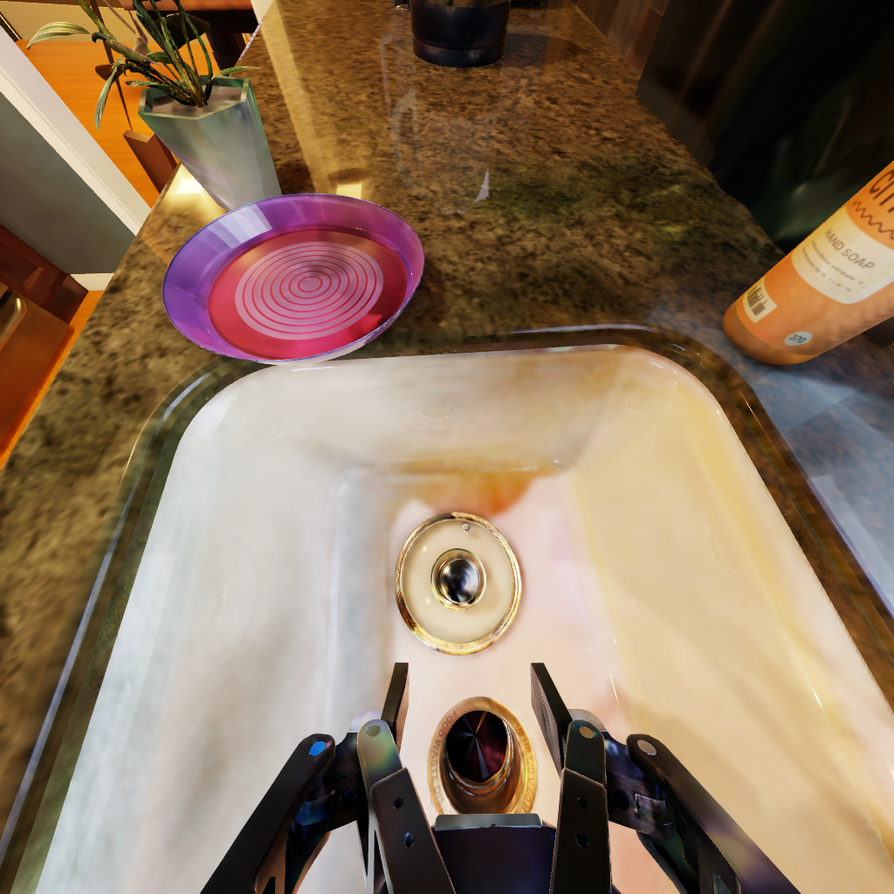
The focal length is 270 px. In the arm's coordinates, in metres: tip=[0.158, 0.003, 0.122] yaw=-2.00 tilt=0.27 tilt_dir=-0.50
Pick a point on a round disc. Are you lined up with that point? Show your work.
Round disc: pixel (462, 571)
Spot straight below the gripper: (454, 614)
Gap right in the picture ≈ 0.007 m
Gap up in the picture ≈ 0.046 m
Picture right, in the arm's axes = (cos(yaw), sin(yaw)) = (cos(-2.00), sin(-2.00)) = (-0.416, -0.909)
Picture up, in the arm's axes = (-sin(yaw), cos(yaw)) = (0.909, -0.416)
Move = gap right × picture right + gap up × picture up = 0.007 × (-0.416, -0.909) + 0.046 × (0.909, -0.416) = (0.039, -0.025) m
New position = tip + move = (0.158, 0.003) + (0.039, -0.025) = (0.197, -0.022) m
Distance to move = √(0.039² + (-0.025)²) = 0.046 m
Lined up (within 0.02 m)? 0.046 ≥ 0.02, so no
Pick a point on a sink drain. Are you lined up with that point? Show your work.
Sink drain: pixel (499, 768)
Spot straight below the gripper: (454, 614)
Gap right in the picture ≈ 0.054 m
Gap up in the picture ≈ -0.168 m
Picture right, in the arm's axes = (cos(yaw), sin(yaw)) = (cos(-2.00), sin(-2.00)) = (-0.416, -0.909)
Picture up, in the arm's axes = (-sin(yaw), cos(yaw)) = (0.909, -0.416)
Move = gap right × picture right + gap up × picture up = 0.054 × (-0.416, -0.909) + (-0.168) × (0.909, -0.416) = (-0.175, 0.021) m
New position = tip + move = (0.158, 0.003) + (-0.175, 0.021) = (-0.017, 0.024) m
Distance to move = √((-0.175)² + 0.021²) = 0.176 m
Lined up (within 0.02 m)? 0.176 ≥ 0.02, so no
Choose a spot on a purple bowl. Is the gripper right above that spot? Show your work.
Purple bowl: pixel (241, 257)
Spot straight below the gripper: (454, 614)
Gap right in the picture ≈ -0.189 m
Gap up in the picture ≈ 0.298 m
Picture right, in the arm's axes = (cos(yaw), sin(yaw)) = (cos(-2.00), sin(-2.00)) = (-0.416, -0.909)
Picture up, in the arm's axes = (-sin(yaw), cos(yaw)) = (0.909, -0.416)
Move = gap right × picture right + gap up × picture up = -0.189 × (-0.416, -0.909) + 0.298 × (0.909, -0.416) = (0.350, 0.048) m
New position = tip + move = (0.158, 0.003) + (0.350, 0.048) = (0.508, 0.051) m
Distance to move = √(0.350² + 0.048²) = 0.353 m
Lined up (within 0.02 m)? 0.353 ≥ 0.02, so no
